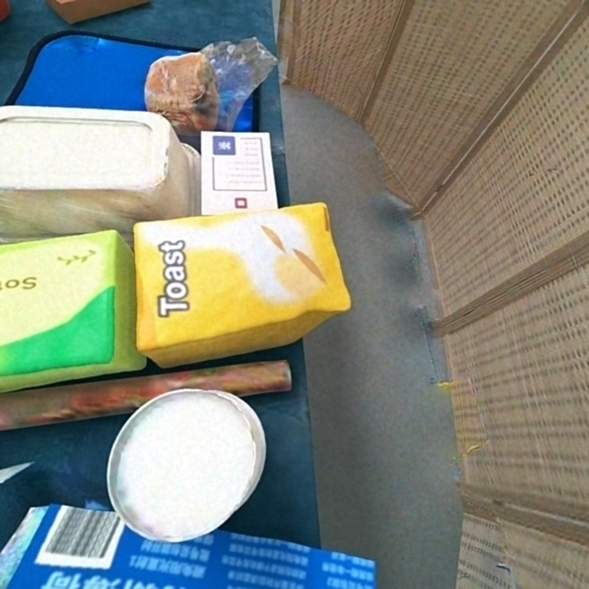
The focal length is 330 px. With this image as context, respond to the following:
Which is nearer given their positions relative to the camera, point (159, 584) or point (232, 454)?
point (232, 454)

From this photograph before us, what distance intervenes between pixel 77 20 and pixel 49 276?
0.431 m

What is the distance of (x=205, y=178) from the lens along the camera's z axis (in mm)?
309

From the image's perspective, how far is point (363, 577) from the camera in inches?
7.53

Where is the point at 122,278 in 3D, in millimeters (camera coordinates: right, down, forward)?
(-124, -11, 235)

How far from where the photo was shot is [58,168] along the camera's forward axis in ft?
0.809

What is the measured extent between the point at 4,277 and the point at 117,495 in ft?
0.585

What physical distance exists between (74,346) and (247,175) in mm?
209

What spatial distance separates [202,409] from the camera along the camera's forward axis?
13.7 centimetres

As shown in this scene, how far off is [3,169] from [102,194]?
2.80 inches

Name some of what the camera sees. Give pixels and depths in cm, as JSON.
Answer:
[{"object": "yellow snack box", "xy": [249, 308], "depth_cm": 22.9}]

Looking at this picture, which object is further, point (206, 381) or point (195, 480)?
point (206, 381)

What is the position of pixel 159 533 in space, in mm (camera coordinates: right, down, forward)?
(-49, 86, 118)

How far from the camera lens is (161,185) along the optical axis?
25.4cm

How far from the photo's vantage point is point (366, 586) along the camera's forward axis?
7.45 inches

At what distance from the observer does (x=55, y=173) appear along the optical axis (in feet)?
0.801

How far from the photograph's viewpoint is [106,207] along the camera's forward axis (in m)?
0.256

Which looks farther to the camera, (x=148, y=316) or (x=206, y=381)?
(x=206, y=381)
